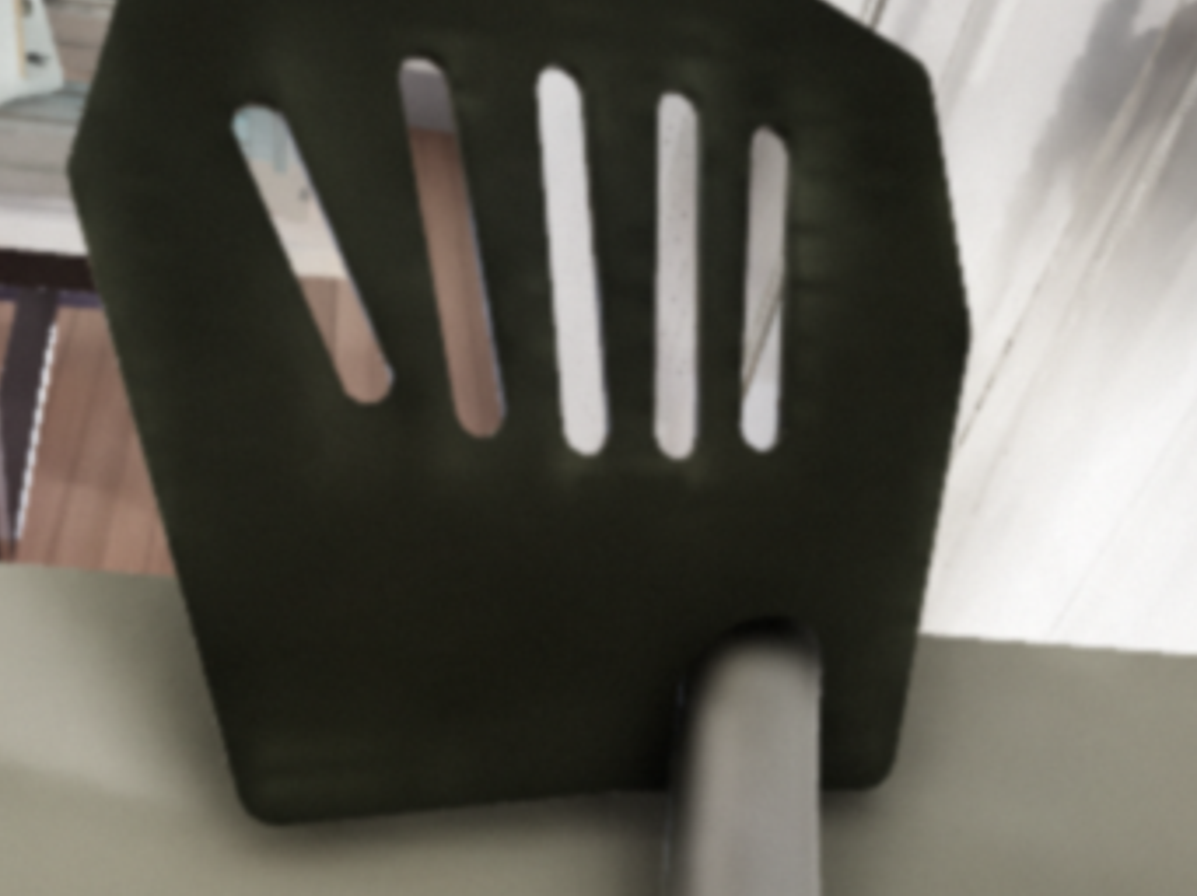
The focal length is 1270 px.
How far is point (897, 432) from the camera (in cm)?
13.2
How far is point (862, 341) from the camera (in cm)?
13.2
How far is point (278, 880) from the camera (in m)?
0.111
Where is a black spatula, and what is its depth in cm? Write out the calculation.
Pixel: (761, 610)
Edge pixels: (193, 644), (916, 644)
Size in the image = 916 - 193 = 723 px
Actual size ≈ 7.2 cm
Depth = focal length · actual size / size in the image = 1270 · 7.2 / 723 = 12.6 cm
